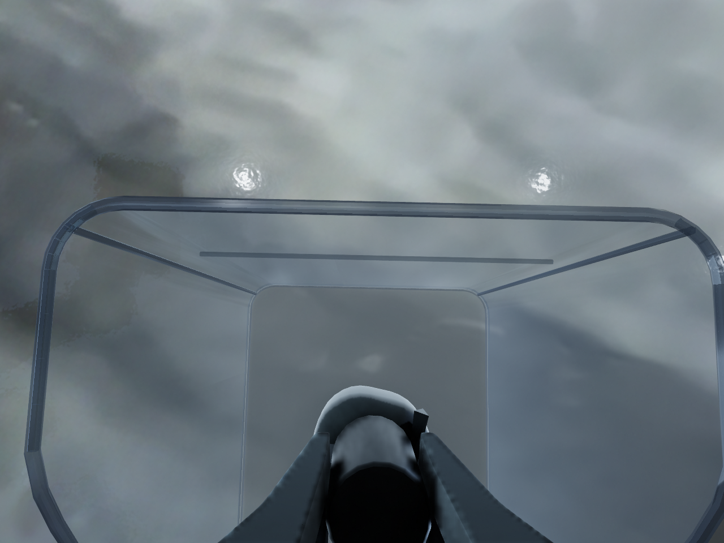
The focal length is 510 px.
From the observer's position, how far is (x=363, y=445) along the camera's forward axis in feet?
0.335

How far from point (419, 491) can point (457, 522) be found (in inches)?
0.59

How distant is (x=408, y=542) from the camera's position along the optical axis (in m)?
0.088

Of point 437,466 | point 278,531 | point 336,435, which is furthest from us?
point 336,435

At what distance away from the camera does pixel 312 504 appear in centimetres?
7.8

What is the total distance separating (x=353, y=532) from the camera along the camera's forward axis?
88 mm

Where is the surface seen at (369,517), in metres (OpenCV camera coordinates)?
(0.001, 0.042, 0.088)

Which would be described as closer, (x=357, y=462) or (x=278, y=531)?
(x=278, y=531)

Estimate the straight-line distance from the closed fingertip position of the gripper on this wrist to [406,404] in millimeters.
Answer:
32

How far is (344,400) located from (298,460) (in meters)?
0.048

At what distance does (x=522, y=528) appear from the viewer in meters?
0.070

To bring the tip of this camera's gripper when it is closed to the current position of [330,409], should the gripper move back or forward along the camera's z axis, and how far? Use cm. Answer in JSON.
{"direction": "forward", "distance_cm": 2.7}

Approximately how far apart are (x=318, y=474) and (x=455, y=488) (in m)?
0.023

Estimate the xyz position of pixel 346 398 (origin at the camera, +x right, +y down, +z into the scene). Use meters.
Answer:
(-0.004, 0.035, 0.141)

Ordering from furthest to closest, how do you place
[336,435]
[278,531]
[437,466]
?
1. [336,435]
2. [437,466]
3. [278,531]

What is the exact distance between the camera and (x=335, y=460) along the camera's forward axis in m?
0.108

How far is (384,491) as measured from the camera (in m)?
0.089

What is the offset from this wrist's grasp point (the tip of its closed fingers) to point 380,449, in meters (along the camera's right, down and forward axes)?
(0.001, -0.006, -0.015)

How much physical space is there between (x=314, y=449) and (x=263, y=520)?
2.7 centimetres

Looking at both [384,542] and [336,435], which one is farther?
[336,435]

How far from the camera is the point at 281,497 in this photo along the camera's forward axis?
0.258 ft

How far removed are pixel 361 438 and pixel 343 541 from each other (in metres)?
0.024

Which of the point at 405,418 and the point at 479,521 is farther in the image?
the point at 405,418

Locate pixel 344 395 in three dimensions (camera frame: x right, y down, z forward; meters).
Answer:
(-0.005, 0.035, 0.145)

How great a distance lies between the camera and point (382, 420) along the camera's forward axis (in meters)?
0.126

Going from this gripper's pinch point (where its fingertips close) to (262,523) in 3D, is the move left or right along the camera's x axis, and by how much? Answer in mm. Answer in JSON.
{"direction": "left", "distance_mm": 16}
